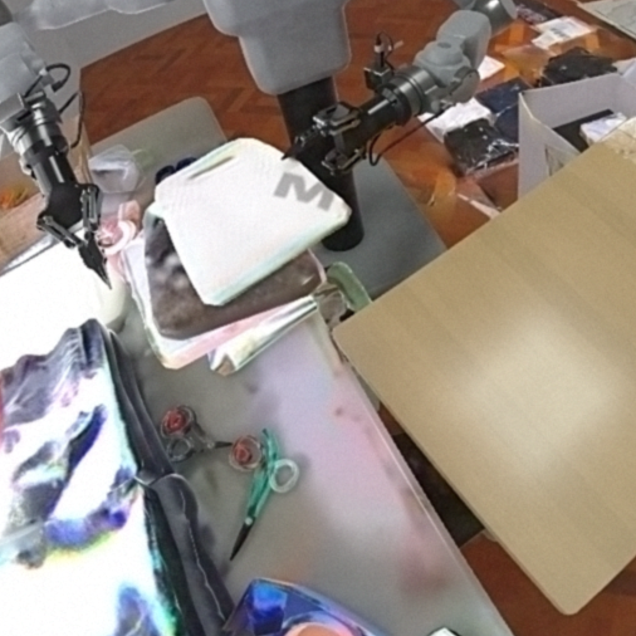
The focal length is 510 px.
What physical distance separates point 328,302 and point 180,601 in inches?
25.83

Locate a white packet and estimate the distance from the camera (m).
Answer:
[253, 221], 0.599 m

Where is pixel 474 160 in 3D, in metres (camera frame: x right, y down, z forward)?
(0.573, -0.566, 1.721)

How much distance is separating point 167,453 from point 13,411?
23.3 centimetres

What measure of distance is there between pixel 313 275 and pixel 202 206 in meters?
0.173

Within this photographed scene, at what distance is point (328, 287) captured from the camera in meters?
1.055

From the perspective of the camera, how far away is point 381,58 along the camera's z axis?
69.3 centimetres

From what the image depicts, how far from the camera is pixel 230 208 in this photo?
2.007 feet

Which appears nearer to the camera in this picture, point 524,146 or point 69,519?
point 69,519

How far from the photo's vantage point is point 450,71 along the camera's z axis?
0.657 meters

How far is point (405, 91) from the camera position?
65.3cm

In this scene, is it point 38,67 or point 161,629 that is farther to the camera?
point 38,67

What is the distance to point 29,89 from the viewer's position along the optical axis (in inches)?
18.74

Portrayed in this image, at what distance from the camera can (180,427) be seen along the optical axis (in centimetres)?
63.6

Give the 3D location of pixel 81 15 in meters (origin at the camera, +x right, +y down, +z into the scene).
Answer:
(-0.425, -0.502, 0.700)

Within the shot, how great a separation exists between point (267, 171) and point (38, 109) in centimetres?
30.9

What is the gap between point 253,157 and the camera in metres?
0.657

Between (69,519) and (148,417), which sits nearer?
(69,519)
